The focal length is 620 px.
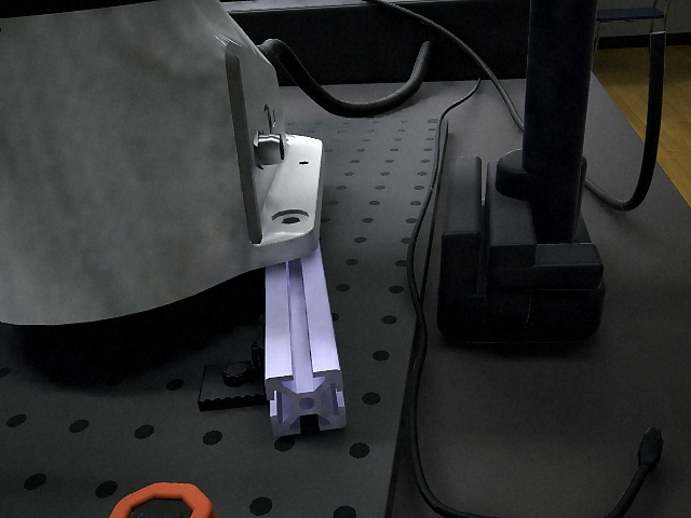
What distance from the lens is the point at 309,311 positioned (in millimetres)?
228

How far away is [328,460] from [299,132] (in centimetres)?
37.4

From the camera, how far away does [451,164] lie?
1.039 feet

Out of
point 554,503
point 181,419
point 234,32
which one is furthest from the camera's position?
point 234,32

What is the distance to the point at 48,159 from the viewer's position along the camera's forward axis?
21.1 centimetres

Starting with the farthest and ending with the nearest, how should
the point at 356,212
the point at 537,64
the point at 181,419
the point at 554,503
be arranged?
the point at 356,212 > the point at 537,64 > the point at 181,419 > the point at 554,503

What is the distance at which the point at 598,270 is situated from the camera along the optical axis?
23.7 cm

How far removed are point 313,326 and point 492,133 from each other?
36.3cm

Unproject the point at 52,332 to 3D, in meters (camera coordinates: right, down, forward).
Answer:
(-0.131, 0.033, 0.278)

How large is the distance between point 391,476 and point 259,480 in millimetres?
41

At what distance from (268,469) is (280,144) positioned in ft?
0.470

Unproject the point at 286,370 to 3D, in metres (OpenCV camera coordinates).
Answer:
(-0.019, 0.036, 0.198)

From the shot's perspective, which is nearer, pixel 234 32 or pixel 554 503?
pixel 554 503

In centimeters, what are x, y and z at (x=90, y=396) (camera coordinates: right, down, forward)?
(-9.7, 5.2, 23.6)

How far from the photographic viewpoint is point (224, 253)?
24.6 cm

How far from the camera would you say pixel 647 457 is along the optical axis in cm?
19.6

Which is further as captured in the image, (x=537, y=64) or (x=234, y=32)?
(x=234, y=32)

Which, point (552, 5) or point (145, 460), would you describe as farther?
point (552, 5)

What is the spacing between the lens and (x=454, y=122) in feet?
1.857

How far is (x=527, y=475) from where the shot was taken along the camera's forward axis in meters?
0.204

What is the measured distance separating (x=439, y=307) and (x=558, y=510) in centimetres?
9.5

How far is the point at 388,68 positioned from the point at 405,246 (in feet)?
1.446

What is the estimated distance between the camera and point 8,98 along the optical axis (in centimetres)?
20.3
